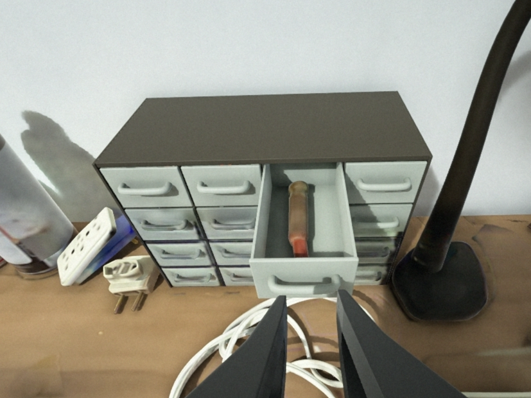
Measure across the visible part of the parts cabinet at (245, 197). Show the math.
Real size: about 22.0 cm
Endpoints: (114, 201), (419, 192)
Size in pixels = sqrt((419 - 114)^2 + (201 - 192)^2) = 305 px
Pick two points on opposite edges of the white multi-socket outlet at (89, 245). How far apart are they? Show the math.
Real size: about 4.1 cm
Endpoints: (80, 232), (102, 264)
Size in pixels = sqrt((102 - 80)^2 + (264 - 232)^2) = 39 px
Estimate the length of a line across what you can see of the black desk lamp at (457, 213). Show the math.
Real size: about 22.8 cm
Endpoints: (431, 320), (506, 16)
Size in pixels = sqrt((506 - 431)^2 + (320 - 16)^2) = 313 px
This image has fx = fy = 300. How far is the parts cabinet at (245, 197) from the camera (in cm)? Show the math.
Distance from the camera = focal length * real size / size in pixels = 300 * 22.0 / 305 = 21.6 cm
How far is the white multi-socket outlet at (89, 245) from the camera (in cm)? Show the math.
Distance from the camera = focal length * real size / size in pixels = 300 * 4.1 / 39 = 31.5 cm
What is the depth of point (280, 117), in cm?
23.0
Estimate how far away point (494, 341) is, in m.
0.26
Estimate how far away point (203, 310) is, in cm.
28.6
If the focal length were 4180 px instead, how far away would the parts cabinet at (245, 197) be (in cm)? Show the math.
Distance from the camera = focal length * real size / size in pixels = 4180 * 22.0 / 305 = 301.5 cm
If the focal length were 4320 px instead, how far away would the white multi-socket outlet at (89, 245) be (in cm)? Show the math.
Distance from the camera = focal length * real size / size in pixels = 4320 * 4.1 / 39 = 454.2 cm
